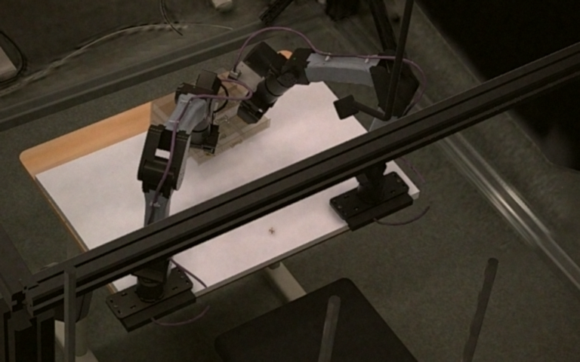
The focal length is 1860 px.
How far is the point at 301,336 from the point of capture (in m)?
4.472

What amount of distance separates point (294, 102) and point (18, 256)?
2.326m

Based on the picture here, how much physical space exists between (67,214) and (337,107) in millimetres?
895

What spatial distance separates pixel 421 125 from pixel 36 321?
63.1 centimetres

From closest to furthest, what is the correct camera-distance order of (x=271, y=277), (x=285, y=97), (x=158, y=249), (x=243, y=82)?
(x=158, y=249) < (x=243, y=82) < (x=285, y=97) < (x=271, y=277)

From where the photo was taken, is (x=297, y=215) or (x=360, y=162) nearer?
(x=360, y=162)

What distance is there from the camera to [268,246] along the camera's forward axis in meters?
4.419

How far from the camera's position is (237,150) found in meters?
4.615

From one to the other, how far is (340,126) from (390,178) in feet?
0.713

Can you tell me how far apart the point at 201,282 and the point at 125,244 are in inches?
66.82

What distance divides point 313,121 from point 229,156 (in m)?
0.250

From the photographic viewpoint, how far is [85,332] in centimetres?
492.7

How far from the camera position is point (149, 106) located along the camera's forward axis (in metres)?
4.713

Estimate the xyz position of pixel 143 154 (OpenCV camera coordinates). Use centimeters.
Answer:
(-31.5, -5.6, 399.6)

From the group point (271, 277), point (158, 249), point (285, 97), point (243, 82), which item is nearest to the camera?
point (158, 249)

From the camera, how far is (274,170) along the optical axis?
4.583 meters

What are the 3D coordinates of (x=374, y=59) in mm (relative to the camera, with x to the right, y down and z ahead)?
(191, -275, 4225)

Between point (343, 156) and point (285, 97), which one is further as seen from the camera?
point (285, 97)

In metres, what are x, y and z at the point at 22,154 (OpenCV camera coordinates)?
(-0.656, -0.066, 4.567)

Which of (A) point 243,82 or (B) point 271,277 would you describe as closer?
(A) point 243,82

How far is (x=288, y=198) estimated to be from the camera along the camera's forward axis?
8.556ft

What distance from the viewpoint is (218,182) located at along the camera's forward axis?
4540 millimetres

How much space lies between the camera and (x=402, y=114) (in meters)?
4.245
